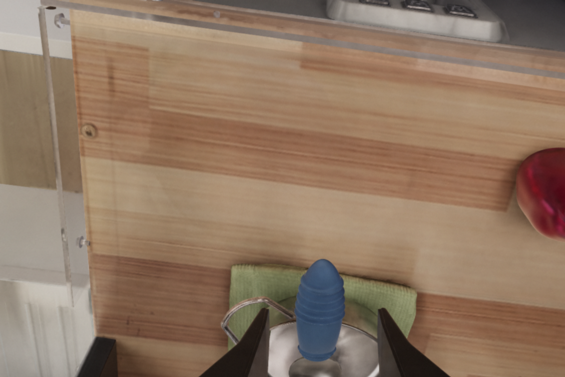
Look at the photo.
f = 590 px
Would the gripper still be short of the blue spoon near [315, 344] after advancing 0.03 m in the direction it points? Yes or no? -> yes
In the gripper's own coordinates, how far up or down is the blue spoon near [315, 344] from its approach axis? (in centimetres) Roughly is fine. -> down: 5
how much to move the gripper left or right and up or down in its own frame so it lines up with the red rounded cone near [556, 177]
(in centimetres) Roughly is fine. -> right: 11 / up: 4
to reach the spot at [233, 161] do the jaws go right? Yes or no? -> no
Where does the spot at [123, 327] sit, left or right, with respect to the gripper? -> left
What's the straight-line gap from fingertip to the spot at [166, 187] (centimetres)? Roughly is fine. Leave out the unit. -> 13
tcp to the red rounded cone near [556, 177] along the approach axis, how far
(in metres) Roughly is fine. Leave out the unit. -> 0.07
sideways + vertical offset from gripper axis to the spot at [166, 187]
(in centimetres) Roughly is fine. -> left: 8 / up: 3
